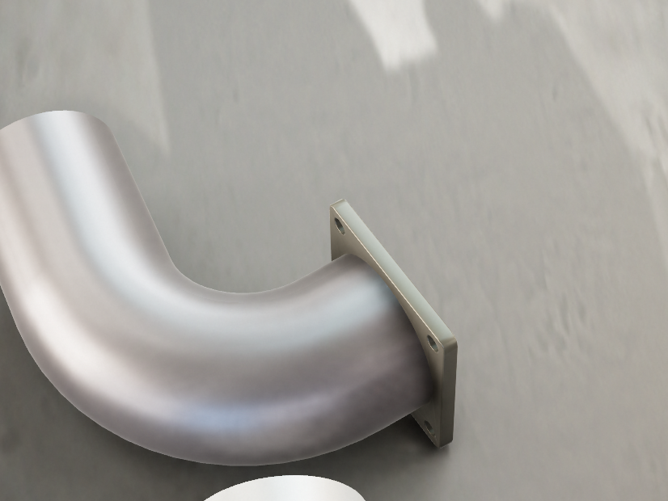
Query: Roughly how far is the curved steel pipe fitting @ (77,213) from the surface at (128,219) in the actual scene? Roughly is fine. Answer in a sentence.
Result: The straight-line distance between the curved steel pipe fitting @ (77,213) and the surface at (128,219) is 3 cm.
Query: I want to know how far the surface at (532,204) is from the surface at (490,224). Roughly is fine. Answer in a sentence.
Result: The vector from the surface at (532,204) to the surface at (490,224) has a length of 3 cm.
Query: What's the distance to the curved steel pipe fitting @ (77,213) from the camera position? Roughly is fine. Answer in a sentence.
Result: The curved steel pipe fitting @ (77,213) sits 114 cm from the camera.
